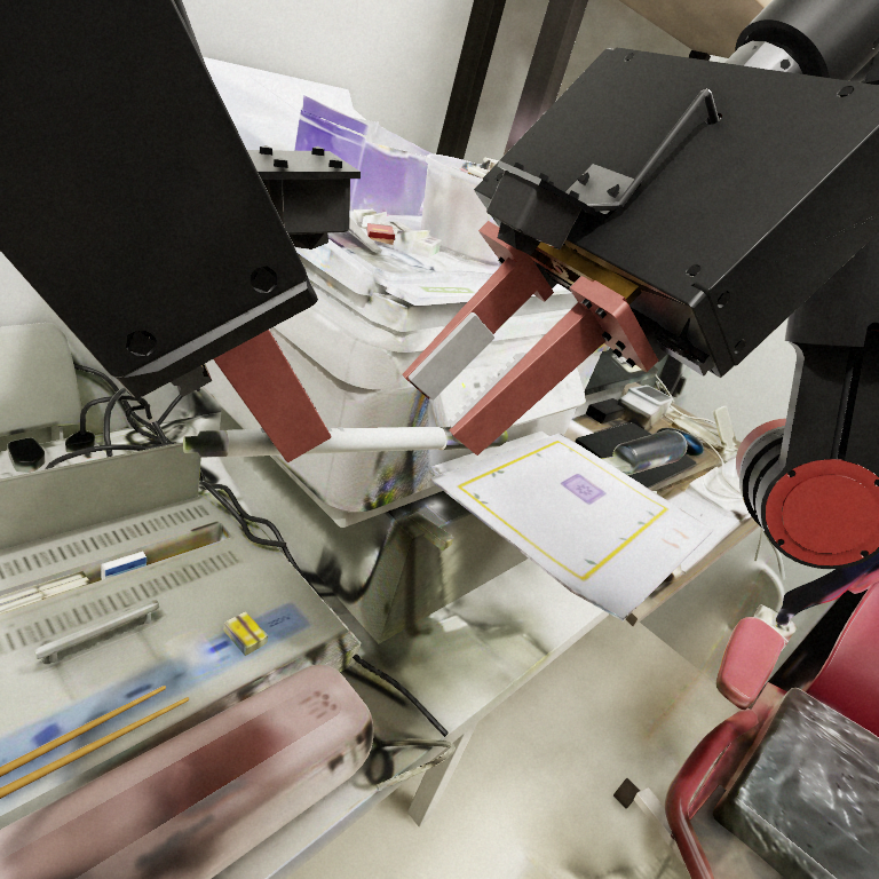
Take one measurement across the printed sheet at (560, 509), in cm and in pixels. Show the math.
Actual size ≈ 19.6 cm
Opposite edges: (482, 460), (667, 576)
Size in pixels = √((667 − 482)² + (576 − 460)²) = 218 px
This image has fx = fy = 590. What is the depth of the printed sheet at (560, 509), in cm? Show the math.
Depth = focal length × actual size / size in pixels = 590 × 19.6 / 218 = 53.0 cm
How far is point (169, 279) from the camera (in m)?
0.111
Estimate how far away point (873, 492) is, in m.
0.301
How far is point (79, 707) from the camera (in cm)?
44.1
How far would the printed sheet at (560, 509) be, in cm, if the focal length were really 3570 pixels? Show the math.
Depth = focal length × actual size / size in pixels = 3570 × 19.6 / 218 = 321.0 cm
